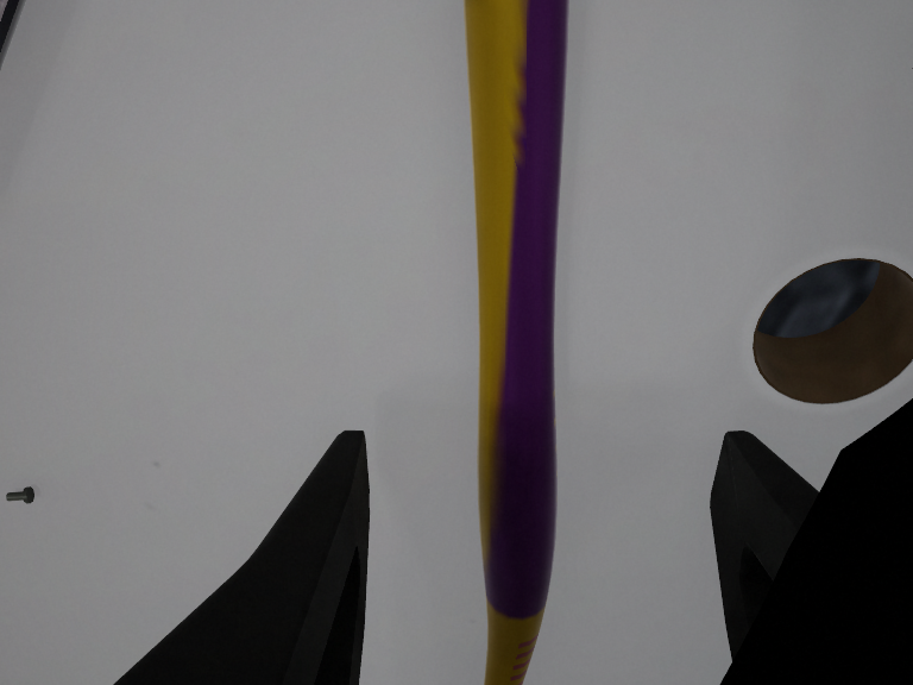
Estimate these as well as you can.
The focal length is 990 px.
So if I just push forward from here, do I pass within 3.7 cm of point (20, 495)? nope
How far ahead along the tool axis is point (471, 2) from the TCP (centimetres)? 0.7 cm
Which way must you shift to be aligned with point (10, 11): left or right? left
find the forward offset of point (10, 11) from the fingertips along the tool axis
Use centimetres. 0.8 cm
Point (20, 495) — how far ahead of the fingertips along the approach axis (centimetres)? 0.7 cm
